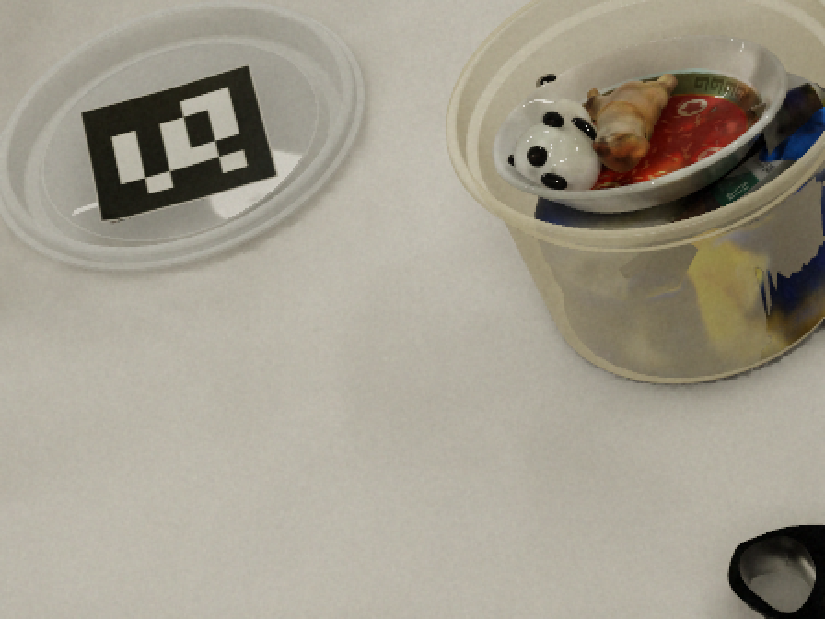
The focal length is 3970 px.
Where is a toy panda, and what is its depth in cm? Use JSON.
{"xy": [564, 135], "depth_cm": 109.5}
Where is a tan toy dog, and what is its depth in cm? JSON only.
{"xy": [639, 109], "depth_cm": 110.8}
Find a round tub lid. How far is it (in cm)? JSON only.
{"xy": [203, 107], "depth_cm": 124.6}
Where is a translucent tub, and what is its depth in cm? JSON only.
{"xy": [660, 297], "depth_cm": 107.6}
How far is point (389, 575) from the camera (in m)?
1.087
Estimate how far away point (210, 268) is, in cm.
119.9
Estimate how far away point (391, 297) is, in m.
1.167
